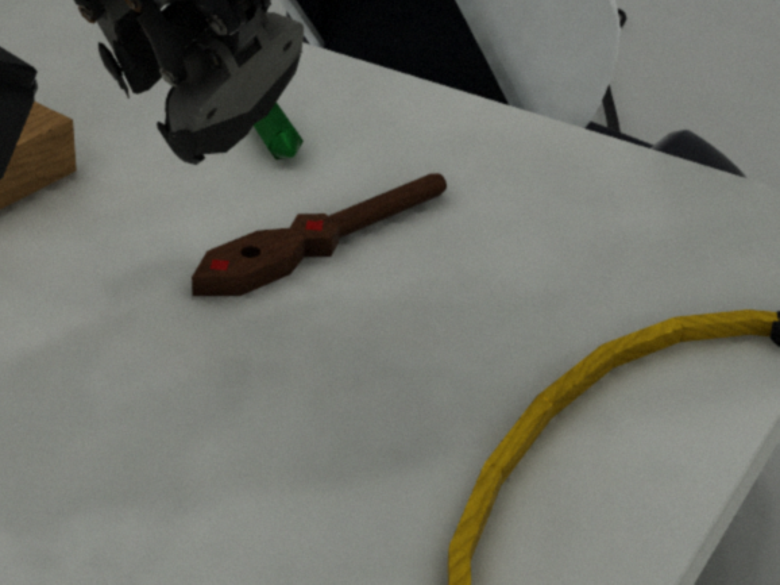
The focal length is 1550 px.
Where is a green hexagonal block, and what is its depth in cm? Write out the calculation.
Pixel: (267, 127)
Endpoints: (264, 144), (292, 124)
Size in pixels = sqrt((292 - 264)^2 + (144 - 124)^2) = 34 px
True size: about 1.6 cm
Distance from the camera = focal length * true size / size in pixels = 1550 * 1.6 / 34 = 72.9 cm
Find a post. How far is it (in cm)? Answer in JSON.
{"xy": [259, 254], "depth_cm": 65.1}
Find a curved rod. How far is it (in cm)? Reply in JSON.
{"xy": [721, 320], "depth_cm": 62.4}
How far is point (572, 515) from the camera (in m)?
0.536
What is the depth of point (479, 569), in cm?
51.2
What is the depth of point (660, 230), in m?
0.697
